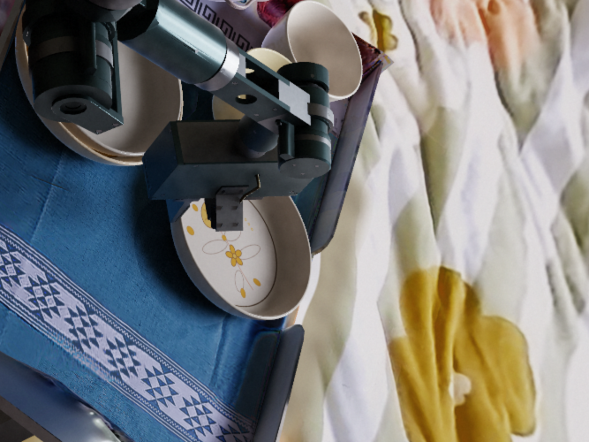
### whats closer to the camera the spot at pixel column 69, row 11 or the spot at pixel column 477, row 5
The spot at pixel column 69, row 11.

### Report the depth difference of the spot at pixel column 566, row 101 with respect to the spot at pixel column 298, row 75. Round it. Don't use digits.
Four feet.

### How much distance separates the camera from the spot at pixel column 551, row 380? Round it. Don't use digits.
Eleven feet.

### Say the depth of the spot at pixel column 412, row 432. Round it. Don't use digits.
Ten feet.

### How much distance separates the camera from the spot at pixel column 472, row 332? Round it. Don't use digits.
Eleven feet.

